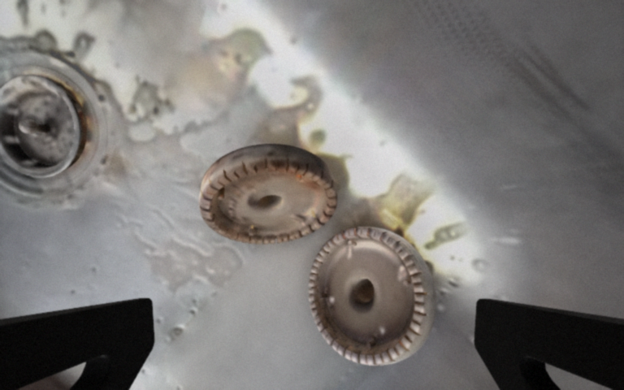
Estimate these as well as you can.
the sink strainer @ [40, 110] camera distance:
16 centimeters
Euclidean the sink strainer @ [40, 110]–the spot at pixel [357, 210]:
22 centimeters
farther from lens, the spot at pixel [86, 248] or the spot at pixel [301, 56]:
the spot at pixel [86, 248]
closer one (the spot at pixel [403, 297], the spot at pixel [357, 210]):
the spot at pixel [403, 297]
